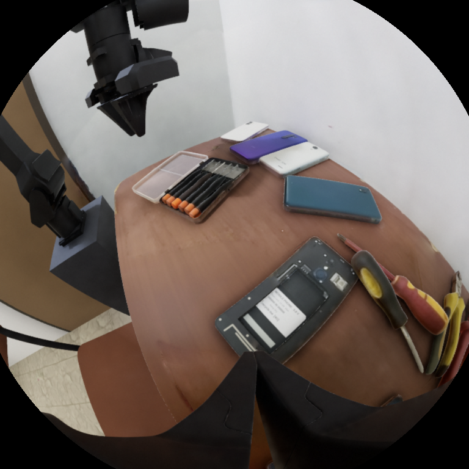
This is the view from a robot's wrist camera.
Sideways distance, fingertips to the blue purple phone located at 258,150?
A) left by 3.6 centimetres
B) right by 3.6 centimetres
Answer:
B
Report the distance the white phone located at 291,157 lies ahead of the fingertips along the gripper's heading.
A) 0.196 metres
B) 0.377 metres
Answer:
A
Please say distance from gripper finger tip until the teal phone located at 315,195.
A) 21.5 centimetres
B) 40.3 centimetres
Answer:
A
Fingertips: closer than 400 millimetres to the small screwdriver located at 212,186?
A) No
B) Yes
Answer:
B
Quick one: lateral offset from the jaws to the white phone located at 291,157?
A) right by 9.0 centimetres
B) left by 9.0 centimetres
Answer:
A
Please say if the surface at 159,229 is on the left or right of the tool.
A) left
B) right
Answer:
A
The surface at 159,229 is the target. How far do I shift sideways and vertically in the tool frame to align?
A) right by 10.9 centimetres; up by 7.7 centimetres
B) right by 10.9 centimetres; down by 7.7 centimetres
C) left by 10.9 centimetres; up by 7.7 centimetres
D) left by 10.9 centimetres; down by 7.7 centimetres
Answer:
C
